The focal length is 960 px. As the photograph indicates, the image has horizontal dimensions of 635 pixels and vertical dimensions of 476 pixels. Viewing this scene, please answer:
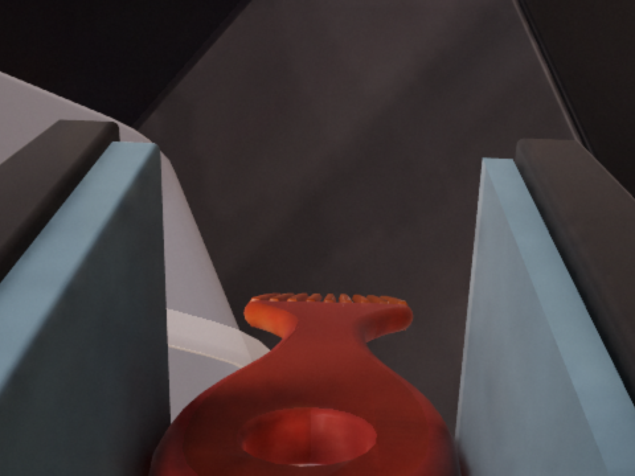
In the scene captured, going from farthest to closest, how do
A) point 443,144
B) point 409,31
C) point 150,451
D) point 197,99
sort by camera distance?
point 197,99, point 409,31, point 443,144, point 150,451

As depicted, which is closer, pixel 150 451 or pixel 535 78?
pixel 150 451

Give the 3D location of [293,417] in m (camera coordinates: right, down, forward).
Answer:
(-0.002, 0.014, 0.074)

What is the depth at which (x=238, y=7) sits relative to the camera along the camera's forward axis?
25.6 cm

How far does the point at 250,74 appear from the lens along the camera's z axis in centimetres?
47.4

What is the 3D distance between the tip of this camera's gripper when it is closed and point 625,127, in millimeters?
257

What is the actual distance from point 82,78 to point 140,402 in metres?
0.219

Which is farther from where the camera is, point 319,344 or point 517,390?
point 319,344

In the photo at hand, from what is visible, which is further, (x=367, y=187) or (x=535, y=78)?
(x=367, y=187)

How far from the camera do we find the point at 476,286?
6.3cm

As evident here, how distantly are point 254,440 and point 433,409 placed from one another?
0.052ft

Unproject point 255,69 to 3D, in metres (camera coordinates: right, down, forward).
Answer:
(-0.030, -0.083, 0.471)

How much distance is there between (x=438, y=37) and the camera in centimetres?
35.1

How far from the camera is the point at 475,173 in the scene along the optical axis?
0.320 meters

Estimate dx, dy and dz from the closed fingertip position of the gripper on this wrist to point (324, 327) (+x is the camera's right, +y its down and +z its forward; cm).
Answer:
(0.1, 0.6, 6.7)

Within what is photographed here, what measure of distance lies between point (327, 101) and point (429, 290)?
115 mm

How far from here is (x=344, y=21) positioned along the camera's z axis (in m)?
0.409

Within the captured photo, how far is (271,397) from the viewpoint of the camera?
0.261 ft

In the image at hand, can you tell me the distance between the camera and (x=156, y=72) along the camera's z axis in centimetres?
26.8

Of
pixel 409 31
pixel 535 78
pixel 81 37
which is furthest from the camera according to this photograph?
pixel 409 31

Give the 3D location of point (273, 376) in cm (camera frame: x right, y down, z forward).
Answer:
(-0.4, 1.3, 9.1)

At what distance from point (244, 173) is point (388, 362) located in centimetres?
15.4

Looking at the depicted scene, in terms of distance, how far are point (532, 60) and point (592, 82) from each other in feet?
0.070

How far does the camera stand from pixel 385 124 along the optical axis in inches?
14.54

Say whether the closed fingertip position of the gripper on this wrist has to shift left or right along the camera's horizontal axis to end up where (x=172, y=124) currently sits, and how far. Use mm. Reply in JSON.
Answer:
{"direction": "left", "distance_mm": 82}

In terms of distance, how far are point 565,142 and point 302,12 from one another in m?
0.392

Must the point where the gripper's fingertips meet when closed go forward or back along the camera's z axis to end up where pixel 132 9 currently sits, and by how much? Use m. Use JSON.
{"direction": "forward", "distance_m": 0.180}
